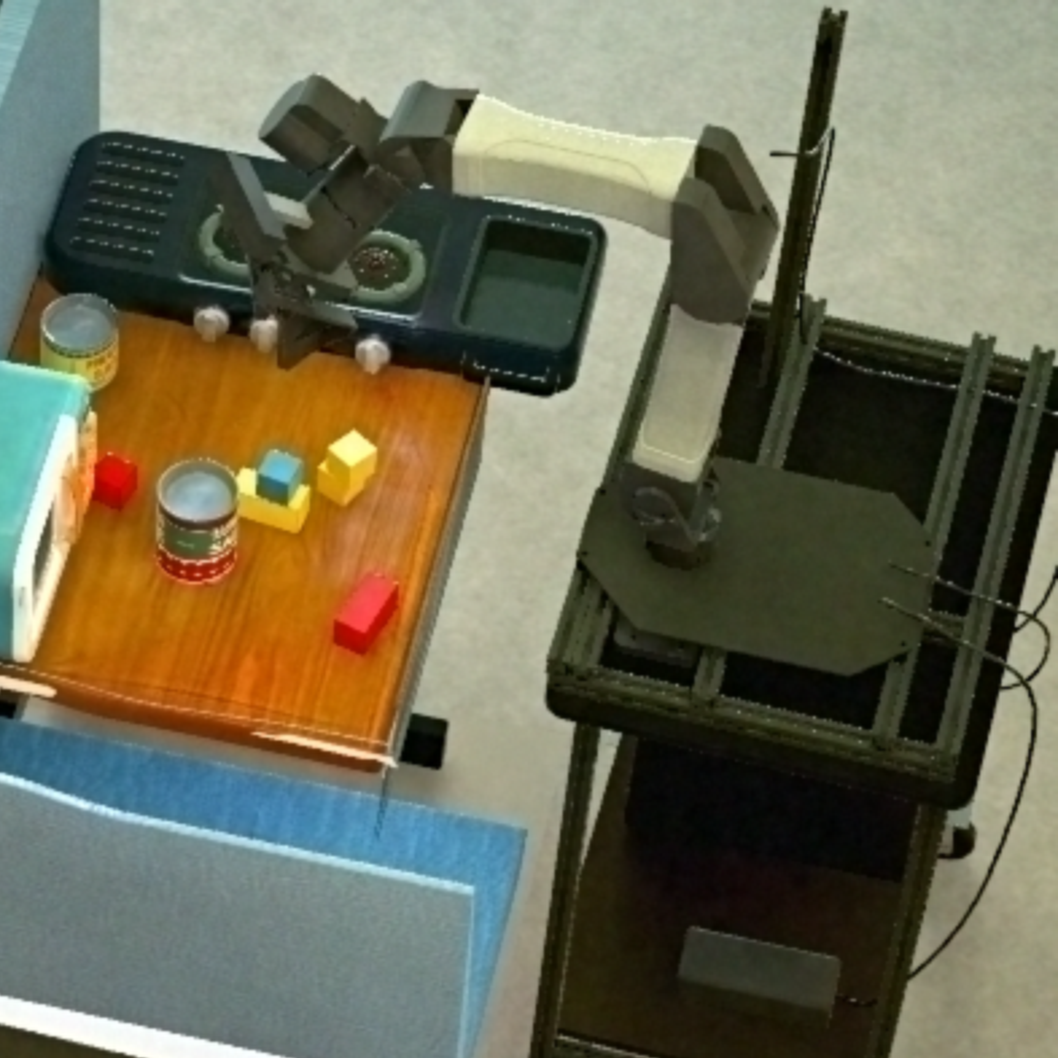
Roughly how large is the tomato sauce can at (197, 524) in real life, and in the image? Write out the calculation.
Actual span ≈ 10.1 cm
Edges: (197, 461), (197, 584)
Apparent span = 584 - 461 = 123 px
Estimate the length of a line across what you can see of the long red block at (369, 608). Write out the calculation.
Actual span ≈ 6.8 cm
Edges: (344, 646), (389, 578)
Apparent span = √((389 - 344)² + (646 - 578)²) = 82 px
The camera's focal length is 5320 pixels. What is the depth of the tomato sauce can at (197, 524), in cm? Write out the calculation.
Distance from the camera = focal length × actual span / apparent span = 5320 × 10.1 / 123 = 436.8 cm
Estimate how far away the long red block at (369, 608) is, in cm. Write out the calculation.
Distance from the camera = focal length × actual span / apparent span = 5320 × 6.8 / 82 = 441.2 cm
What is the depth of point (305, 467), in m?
4.452
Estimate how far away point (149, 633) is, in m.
4.332
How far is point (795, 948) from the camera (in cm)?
479.4
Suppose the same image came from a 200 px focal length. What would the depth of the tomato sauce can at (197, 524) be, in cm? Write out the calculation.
Distance from the camera = focal length × actual span / apparent span = 200 × 10.1 / 123 = 16.4 cm
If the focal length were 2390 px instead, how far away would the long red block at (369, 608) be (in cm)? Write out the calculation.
Distance from the camera = focal length × actual span / apparent span = 2390 × 6.8 / 82 = 198.2 cm
